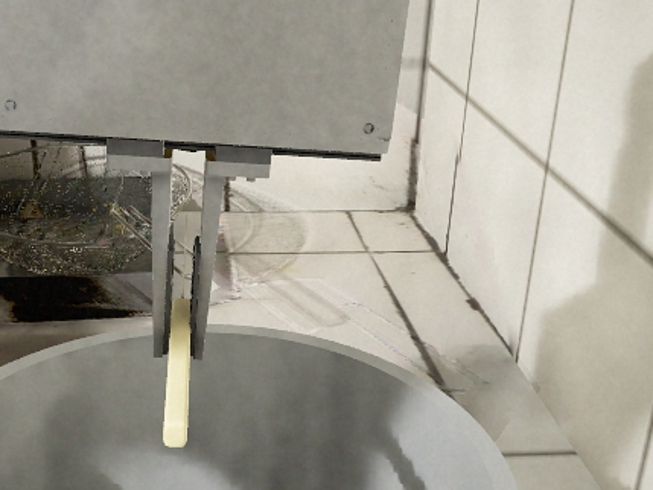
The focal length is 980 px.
Please tell me the depth of the wire strainer at x=47, y=146 as seen from the camera. (Unit: cm) Answer: ~148.0 centimeters
In this image, which is closer: the point at x=256, y=221 or the knife at x=181, y=346? Answer: the knife at x=181, y=346
Range to the point at x=524, y=309? (Unit: cm) Answer: ~119.4 centimeters
